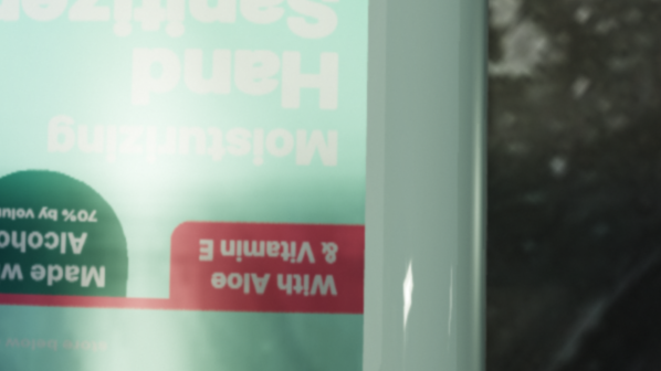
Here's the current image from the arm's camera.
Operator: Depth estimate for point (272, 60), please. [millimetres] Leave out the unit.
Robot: 160
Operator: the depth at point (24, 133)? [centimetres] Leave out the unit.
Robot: 16.0
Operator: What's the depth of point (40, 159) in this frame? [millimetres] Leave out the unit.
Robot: 159
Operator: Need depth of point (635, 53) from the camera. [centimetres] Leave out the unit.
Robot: 20.7
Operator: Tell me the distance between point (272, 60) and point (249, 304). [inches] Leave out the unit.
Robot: 1.1
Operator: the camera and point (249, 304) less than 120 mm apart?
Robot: No.
